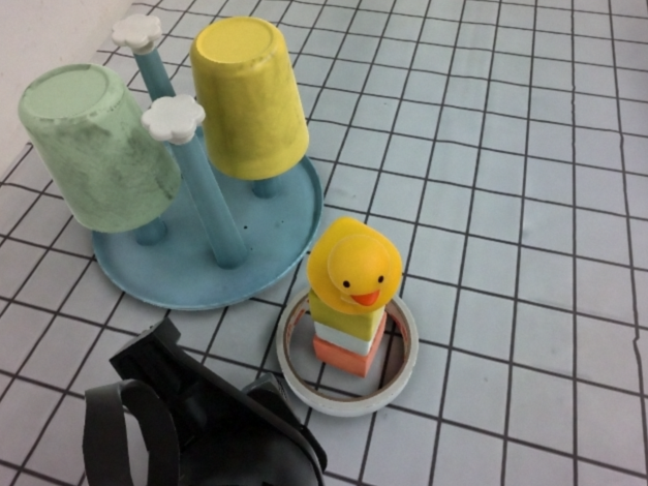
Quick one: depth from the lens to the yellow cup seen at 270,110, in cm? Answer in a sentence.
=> In camera coordinates, the yellow cup seen at 270,110 has a depth of 28.4 centimeters.
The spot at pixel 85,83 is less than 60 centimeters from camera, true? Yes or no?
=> Yes.
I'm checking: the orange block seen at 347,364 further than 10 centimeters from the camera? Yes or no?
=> Yes.
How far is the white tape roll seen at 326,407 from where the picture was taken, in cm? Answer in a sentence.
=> The camera sees the white tape roll seen at 326,407 at a depth of 27.4 centimeters.
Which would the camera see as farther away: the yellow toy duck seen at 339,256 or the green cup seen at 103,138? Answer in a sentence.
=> Comparing the yellow toy duck seen at 339,256 with the green cup seen at 103,138, the object at greater depth is the green cup.
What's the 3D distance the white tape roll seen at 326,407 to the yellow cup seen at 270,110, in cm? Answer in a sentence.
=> The actual distance between the white tape roll seen at 326,407 and the yellow cup seen at 270,110 is close to 18.2 centimeters.
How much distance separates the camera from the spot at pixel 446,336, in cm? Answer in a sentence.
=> The spot at pixel 446,336 is at a depth of 31.1 centimeters.
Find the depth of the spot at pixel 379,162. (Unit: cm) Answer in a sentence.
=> The distance from the camera to the spot at pixel 379,162 is 39.9 centimeters.
